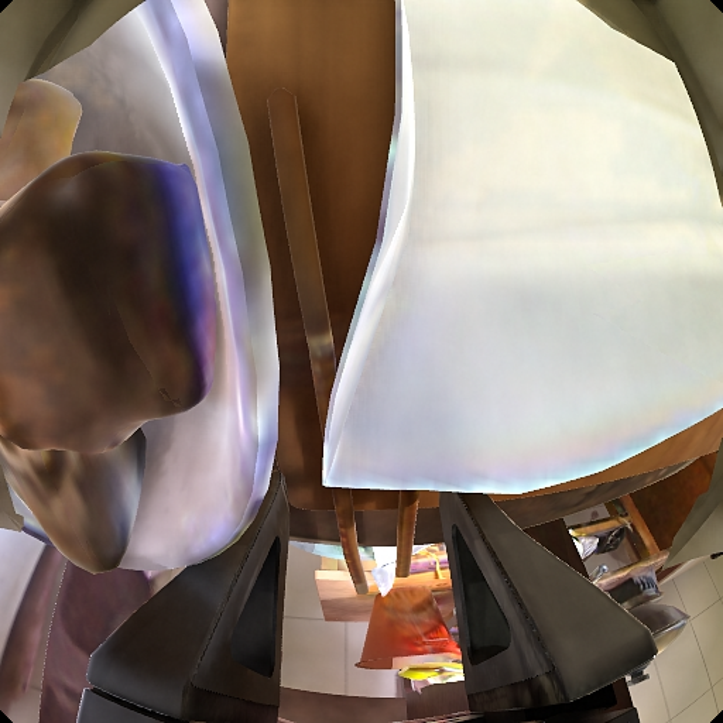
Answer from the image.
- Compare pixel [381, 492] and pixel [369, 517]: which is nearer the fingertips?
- Pixel [381, 492].
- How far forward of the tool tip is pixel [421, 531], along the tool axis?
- 19 mm.
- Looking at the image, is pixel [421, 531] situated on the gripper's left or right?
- Right.
